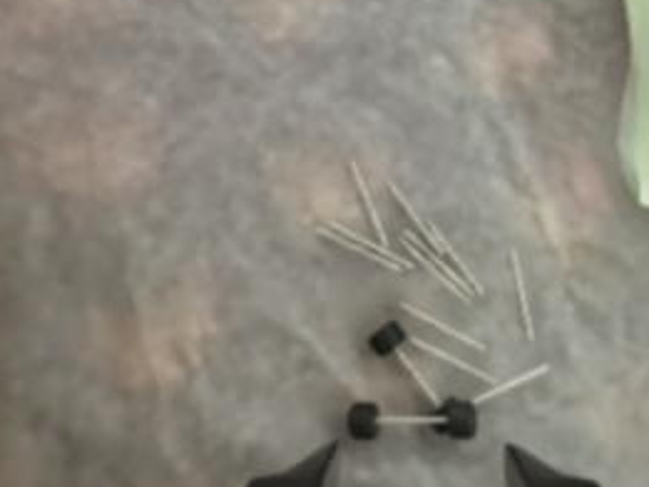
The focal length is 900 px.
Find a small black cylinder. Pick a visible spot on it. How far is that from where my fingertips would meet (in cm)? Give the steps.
Where the fingertips would meet: at (421, 456), depth ~ 19.3 cm
Small black cylinder: at (461, 421), depth ~ 20.6 cm
Ahead = object depth - fingertip depth = 20.6 - 19.3 = 1.3 cm
Right of the fingertips ~ 0.9 cm
Down from the fingertips ~ -0.3 cm
Total distance = sqrt(ahead**2 + right**2 + down**2) = sqrt(1.3**2 + 0.9**2 + (-0.3)**2) = 1.6 cm
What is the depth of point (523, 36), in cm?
25.8
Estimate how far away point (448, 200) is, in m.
0.24
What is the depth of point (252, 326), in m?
0.22
